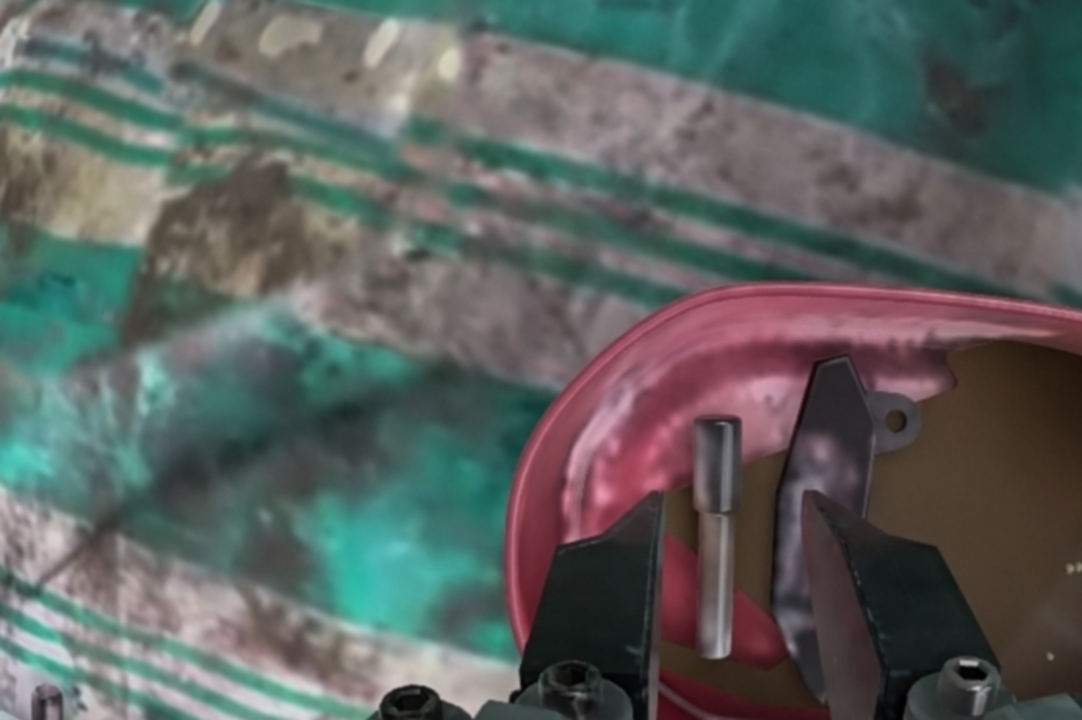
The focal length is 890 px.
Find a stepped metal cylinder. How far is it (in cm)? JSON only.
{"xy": [714, 630], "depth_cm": 22.2}
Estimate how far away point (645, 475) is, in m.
0.23
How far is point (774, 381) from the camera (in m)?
0.22
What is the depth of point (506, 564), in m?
0.19
